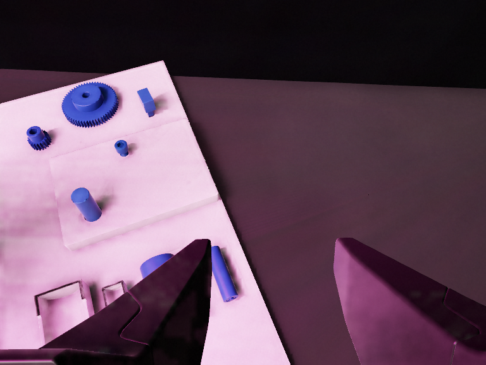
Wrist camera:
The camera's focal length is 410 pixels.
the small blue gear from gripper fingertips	402mm
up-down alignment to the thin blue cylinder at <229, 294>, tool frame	151mm down
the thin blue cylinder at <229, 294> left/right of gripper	left
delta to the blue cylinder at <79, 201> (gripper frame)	149mm left; 79mm down; 233mm forward
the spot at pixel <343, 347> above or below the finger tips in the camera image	below
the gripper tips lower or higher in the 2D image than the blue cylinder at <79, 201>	lower
